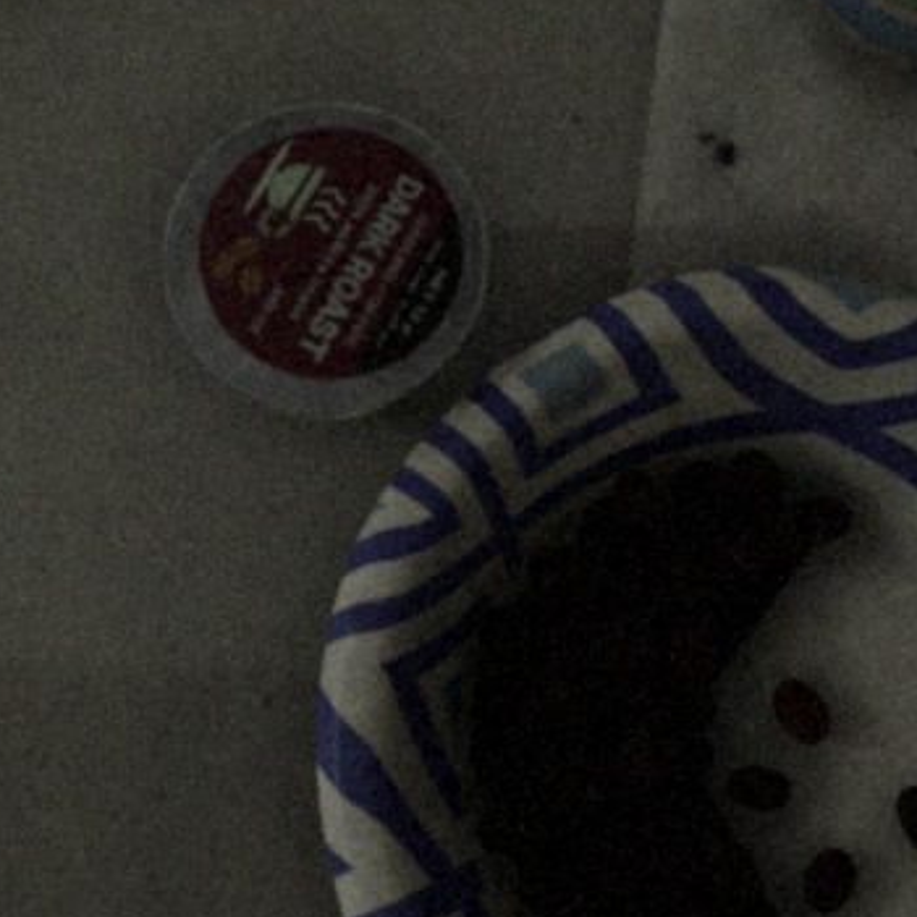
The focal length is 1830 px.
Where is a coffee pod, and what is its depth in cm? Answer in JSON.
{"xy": [268, 247], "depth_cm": 28.2}
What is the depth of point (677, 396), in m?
0.297
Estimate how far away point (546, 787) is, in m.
0.289
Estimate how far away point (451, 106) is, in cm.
33.6
